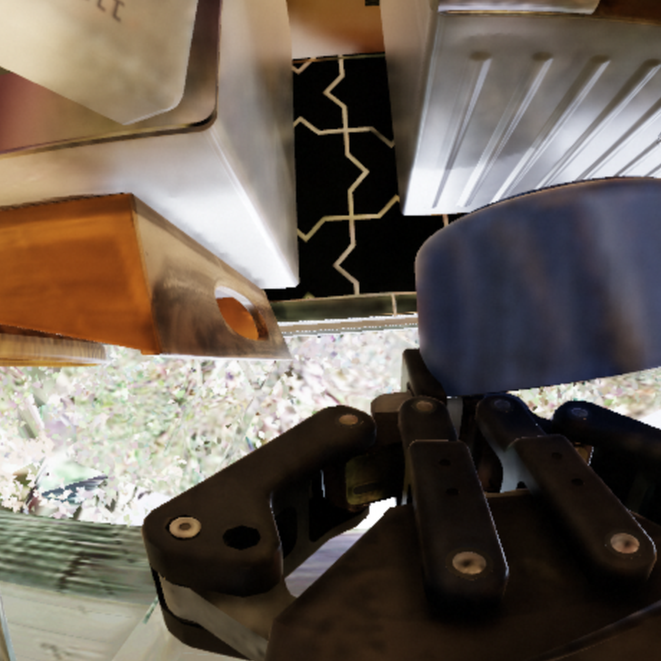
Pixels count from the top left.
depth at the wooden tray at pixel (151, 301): 19 centimeters
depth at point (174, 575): 8 centimeters
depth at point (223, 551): 8 centimeters
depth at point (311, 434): 11 centimeters
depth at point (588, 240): 11 centimeters
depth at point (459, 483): 9 centimeters
